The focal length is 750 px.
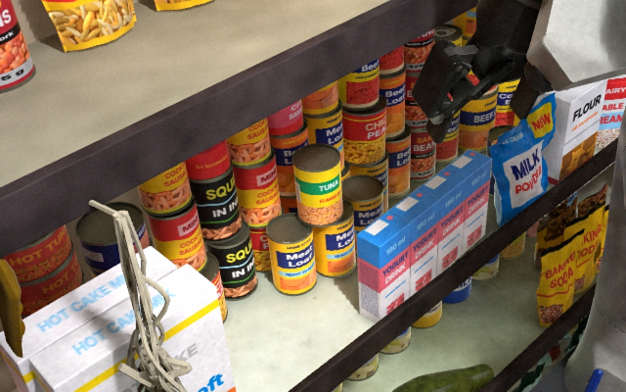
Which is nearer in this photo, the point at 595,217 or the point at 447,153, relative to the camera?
the point at 447,153

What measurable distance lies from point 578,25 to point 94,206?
333mm

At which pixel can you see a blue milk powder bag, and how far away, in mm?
(515, 181), 921 mm

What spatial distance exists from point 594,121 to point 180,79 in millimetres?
645

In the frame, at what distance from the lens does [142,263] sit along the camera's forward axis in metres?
0.476

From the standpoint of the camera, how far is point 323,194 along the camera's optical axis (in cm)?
81.7

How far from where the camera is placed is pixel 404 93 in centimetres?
94.5

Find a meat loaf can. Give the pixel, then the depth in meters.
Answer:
(300, 255), 0.843 meters

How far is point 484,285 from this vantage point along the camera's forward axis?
129.4 centimetres

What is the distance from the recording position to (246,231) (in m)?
0.851

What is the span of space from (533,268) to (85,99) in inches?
37.79

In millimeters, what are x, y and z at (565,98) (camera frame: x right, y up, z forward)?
(318, 122, 944)

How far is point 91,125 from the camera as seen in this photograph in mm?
530

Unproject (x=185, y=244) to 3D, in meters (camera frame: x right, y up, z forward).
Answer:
(-0.133, -0.050, 0.780)

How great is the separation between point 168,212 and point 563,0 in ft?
1.412

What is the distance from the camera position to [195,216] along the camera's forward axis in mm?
778

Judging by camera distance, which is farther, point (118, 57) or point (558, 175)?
point (558, 175)

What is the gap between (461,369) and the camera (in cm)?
109.8

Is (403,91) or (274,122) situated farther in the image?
(403,91)

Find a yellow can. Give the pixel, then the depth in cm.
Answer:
[312, 194], 81.7 cm
